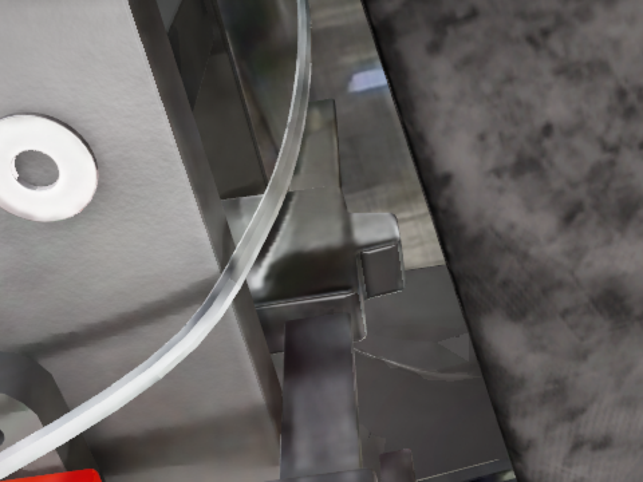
### Give me the direct distance from the spot at pixel column 427, row 285 to the washer at column 78, row 172.
About 112.1 cm.

### Tell me the distance from the viewpoint to the washer at column 78, row 172.
About 16.0 cm.

### Estimate the depth separation of the spot at pixel column 430, row 204 relative to the spot at pixel column 30, row 139.
About 3.7 cm.

### distance from camera to the spot at pixel column 484, row 141?
About 18.3 cm.

### Need to know if the spot at pixel column 453, row 81 is further from the camera than the spot at pixel column 427, row 285. Write 1 for yes and 0 for no.
0

### If I'm looking through this camera, how far away is the spot at pixel column 373, row 154?
About 115.4 cm.

### please estimate depth for the spot at pixel column 225, row 10
About 104.6 cm.

